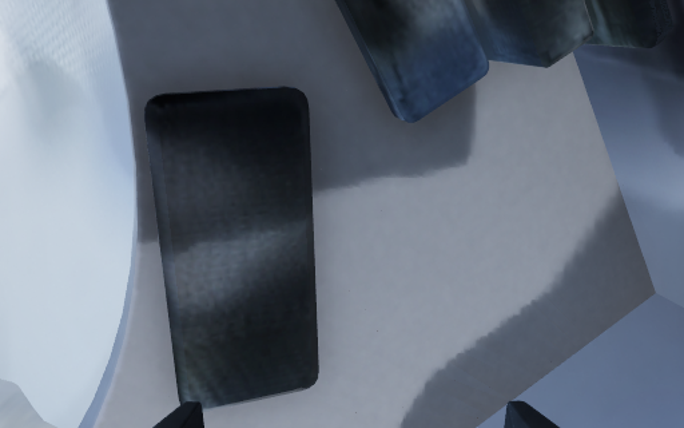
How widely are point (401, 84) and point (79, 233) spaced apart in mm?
131

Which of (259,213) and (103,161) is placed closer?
(259,213)

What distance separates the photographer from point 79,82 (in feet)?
0.695

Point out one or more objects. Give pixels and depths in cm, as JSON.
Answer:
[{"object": "black rectangular slab", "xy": [253, 331], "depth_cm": 17.5}]

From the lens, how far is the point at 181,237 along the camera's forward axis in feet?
0.526

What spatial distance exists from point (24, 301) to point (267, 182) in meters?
0.133

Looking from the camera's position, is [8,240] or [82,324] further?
[8,240]

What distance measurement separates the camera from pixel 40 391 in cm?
21.8

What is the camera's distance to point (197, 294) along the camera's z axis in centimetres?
16.6

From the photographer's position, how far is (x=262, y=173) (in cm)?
16.2

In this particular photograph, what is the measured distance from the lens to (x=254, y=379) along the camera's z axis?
18.0cm

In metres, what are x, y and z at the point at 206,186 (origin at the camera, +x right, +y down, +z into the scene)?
(-0.035, -0.007, 0.159)

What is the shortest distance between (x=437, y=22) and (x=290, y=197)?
2.40 inches

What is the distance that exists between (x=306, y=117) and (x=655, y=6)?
0.287 ft

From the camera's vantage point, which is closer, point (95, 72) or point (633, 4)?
point (633, 4)

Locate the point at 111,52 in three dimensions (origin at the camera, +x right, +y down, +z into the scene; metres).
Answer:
(-0.067, -0.047, 0.180)

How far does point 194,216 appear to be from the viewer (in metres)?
0.160

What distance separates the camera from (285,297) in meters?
0.175
